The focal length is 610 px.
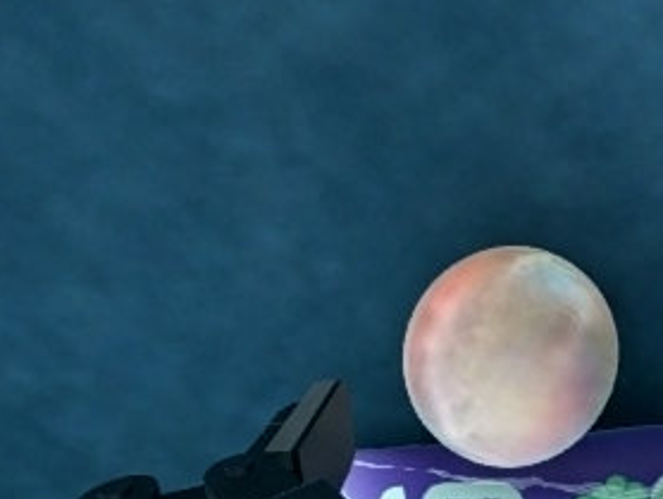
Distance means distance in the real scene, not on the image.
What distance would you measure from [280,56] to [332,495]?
0.15 meters

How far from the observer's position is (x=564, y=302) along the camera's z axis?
0.457 feet

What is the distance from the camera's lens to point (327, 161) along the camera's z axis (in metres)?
0.20

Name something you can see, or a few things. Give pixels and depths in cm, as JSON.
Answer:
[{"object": "pale round toy", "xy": [542, 354], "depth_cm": 13.6}]

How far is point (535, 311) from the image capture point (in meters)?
0.14

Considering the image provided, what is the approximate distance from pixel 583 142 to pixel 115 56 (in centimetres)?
14.6

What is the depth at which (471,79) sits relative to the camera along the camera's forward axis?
18.8 cm

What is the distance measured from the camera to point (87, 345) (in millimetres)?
239

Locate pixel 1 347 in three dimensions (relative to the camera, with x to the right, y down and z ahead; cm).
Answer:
(-10.9, 3.7, 24.8)

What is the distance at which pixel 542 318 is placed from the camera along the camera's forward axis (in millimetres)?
138

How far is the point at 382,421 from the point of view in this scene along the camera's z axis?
217 mm

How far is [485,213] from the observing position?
0.19 meters

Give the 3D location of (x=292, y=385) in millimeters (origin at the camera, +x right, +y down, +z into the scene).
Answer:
(-11, 49, 223)

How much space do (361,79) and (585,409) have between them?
12.0 centimetres

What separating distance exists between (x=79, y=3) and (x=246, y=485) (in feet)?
0.55
